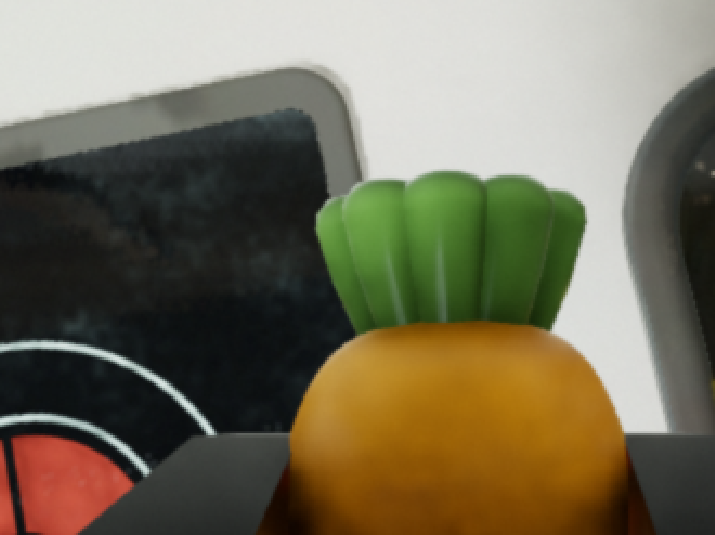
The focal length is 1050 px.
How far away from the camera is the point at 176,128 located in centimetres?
23.4

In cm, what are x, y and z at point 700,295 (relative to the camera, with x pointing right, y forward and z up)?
(9.4, 27.9, -0.8)

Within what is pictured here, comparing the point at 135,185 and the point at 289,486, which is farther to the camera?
the point at 135,185

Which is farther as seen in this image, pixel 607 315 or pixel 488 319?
pixel 607 315

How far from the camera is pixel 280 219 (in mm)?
229

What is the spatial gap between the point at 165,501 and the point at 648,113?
0.534ft

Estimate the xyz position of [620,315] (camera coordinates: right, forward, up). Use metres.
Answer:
(0.057, 0.223, -0.010)

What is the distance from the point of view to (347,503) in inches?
3.93

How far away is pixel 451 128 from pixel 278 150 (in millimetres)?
38

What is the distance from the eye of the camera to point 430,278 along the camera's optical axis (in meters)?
0.107

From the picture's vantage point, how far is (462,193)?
0.106m

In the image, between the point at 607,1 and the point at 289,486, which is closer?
the point at 289,486

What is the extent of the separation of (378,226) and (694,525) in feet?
0.141

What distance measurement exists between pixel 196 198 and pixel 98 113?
2.9cm

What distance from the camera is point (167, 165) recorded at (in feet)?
0.763

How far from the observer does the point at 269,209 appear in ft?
0.752

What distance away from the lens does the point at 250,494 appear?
0.100 meters

